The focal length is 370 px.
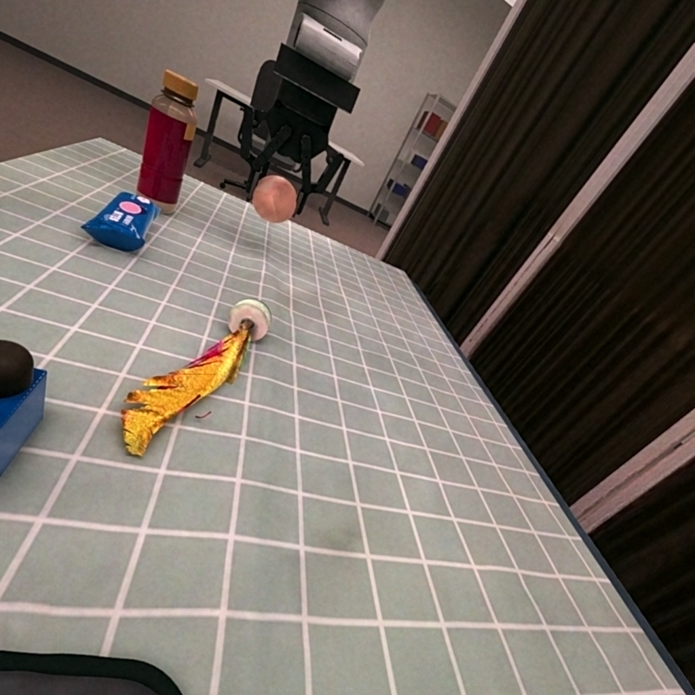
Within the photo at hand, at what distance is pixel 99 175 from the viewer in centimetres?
54.4

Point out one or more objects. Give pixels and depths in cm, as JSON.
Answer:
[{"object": "blue snack packet", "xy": [119, 222], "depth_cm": 39.3}, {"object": "pinkish ovoid", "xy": [271, 195], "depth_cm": 48.9}, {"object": "red coffee bottle", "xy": [165, 115], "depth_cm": 46.4}]

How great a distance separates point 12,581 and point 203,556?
0.258 ft

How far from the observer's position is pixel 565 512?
15.83 inches

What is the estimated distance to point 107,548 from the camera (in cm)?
18.5

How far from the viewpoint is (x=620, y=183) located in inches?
29.91

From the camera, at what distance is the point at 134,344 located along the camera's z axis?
30.5 centimetres

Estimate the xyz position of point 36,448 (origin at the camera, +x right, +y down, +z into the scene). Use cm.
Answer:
(-17.5, 5.7, 20.7)

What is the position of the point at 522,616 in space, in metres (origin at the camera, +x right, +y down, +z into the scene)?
(0.126, 0.193, 0.265)

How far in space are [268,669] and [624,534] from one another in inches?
27.81

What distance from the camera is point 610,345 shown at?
2.365 ft

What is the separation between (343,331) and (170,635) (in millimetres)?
374

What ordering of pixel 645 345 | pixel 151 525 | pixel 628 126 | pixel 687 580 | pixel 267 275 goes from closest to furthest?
pixel 151 525 → pixel 267 275 → pixel 687 580 → pixel 645 345 → pixel 628 126

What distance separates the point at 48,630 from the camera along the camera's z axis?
153mm

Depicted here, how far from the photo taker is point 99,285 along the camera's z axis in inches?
13.60

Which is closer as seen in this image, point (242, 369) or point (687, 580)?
point (242, 369)

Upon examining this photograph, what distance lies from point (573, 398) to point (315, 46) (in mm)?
755

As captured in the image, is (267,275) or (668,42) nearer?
(267,275)
